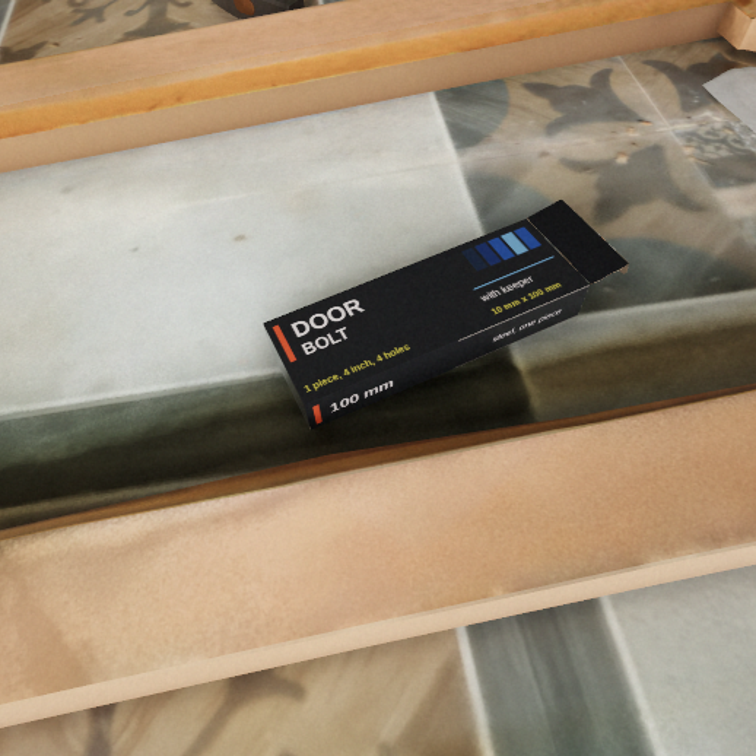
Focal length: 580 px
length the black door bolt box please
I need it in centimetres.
15.3

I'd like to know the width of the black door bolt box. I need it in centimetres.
5.2

